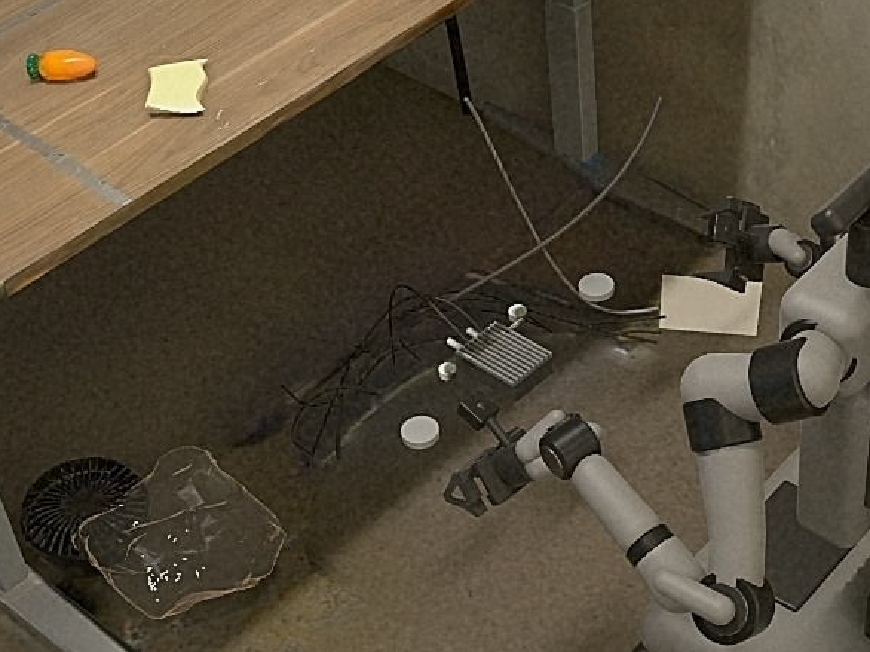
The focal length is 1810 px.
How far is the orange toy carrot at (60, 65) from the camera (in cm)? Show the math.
Real size ≈ 9.3 cm
Edge pixels: (26, 65), (96, 65)
Apparent size = 96 - 26 = 70 px
Distance from the camera = focal length × real size / apparent size = 1810 × 9.3 / 70 = 240.5 cm
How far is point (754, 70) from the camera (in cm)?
318.9
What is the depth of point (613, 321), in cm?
326.9
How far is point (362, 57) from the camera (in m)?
2.421
